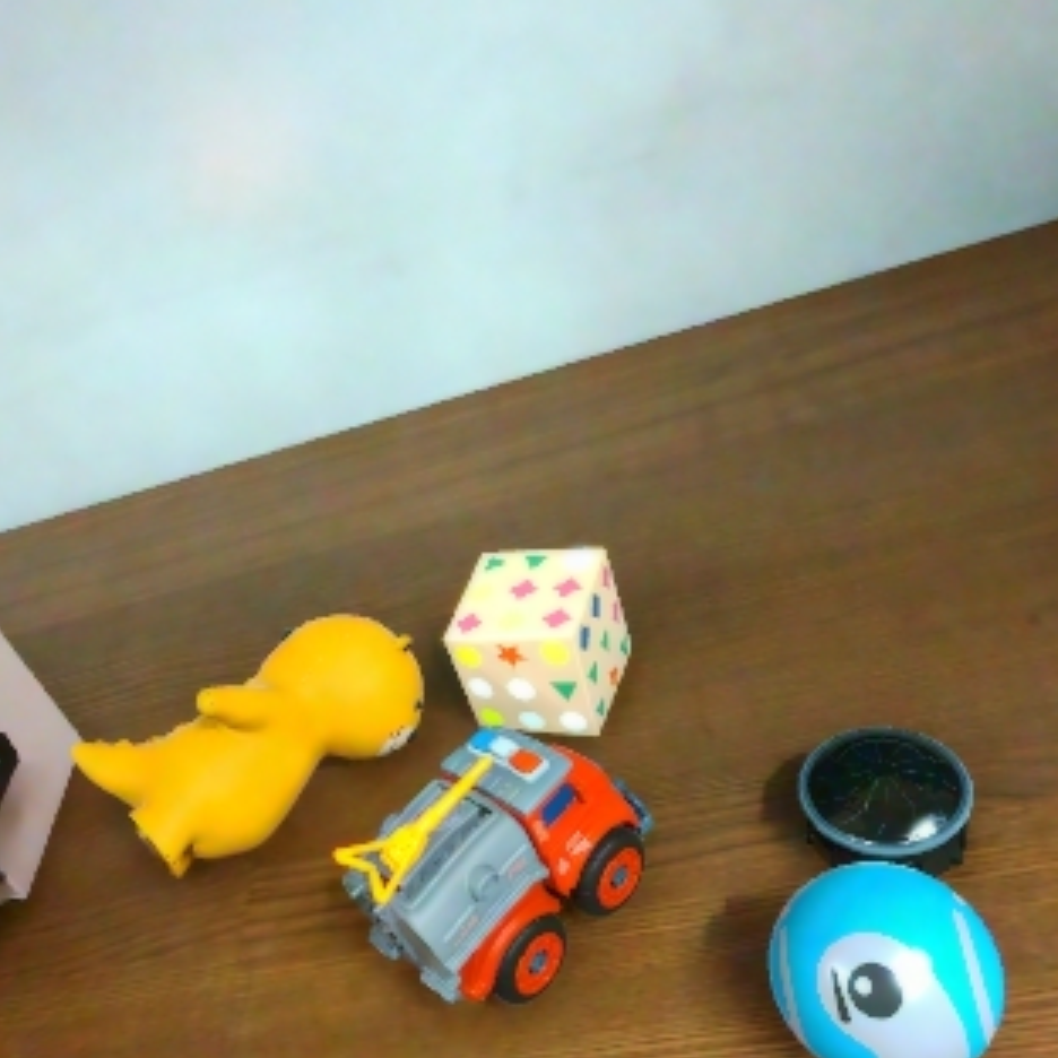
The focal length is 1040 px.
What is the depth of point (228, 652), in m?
0.57
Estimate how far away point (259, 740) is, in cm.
42.6
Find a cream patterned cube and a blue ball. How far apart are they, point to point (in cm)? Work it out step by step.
Cream patterned cube: at (554, 652), depth ≈ 41.1 cm
Blue ball: at (883, 1019), depth ≈ 26.7 cm
Gap across the image ≈ 11.4 cm
Depth gap = 41.1 − 26.7 = 14.4 cm
Distance = √(gap across the image² + depth gap²) = √(11.4² + 14.4²) = 18.4 cm
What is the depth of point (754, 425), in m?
0.57
